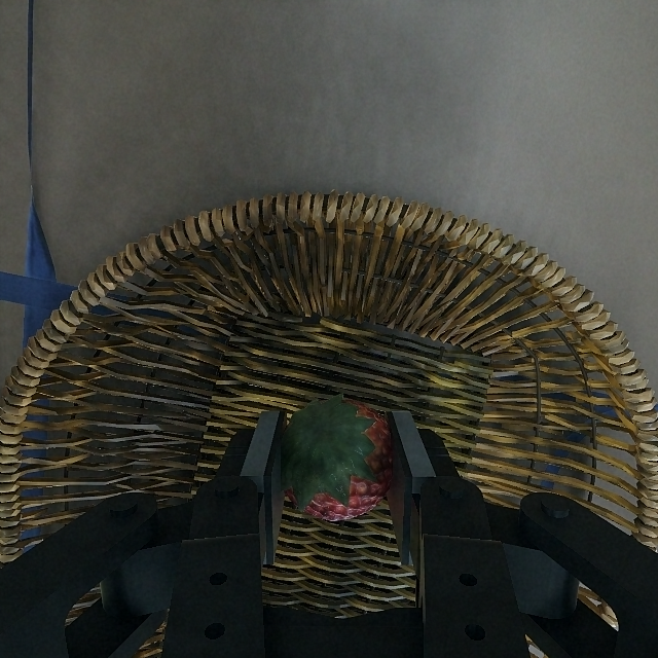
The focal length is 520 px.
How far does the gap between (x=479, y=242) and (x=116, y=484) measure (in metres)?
0.143

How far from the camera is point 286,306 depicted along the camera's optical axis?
171 millimetres

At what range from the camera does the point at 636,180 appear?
170 mm

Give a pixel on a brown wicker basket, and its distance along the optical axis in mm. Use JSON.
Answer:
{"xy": [349, 302], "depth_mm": 171}

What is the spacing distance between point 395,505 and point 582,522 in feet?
0.145

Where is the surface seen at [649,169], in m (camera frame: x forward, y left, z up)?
(0.169, -0.105, 0.052)

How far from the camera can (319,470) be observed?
0.400ft

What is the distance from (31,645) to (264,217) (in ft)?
0.321

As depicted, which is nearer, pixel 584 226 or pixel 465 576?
pixel 465 576

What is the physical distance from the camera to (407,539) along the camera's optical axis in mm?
114

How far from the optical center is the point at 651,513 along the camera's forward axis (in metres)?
0.157

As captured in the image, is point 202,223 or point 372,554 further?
point 372,554

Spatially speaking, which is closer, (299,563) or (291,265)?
(291,265)

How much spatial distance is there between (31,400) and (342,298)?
97 mm

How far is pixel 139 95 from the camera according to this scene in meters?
0.164

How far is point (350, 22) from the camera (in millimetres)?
158

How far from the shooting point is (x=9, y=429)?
14.8 centimetres

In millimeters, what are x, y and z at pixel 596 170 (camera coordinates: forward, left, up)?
(170, -88, 52)

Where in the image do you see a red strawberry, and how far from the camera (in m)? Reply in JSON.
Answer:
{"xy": [320, 459], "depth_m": 0.123}
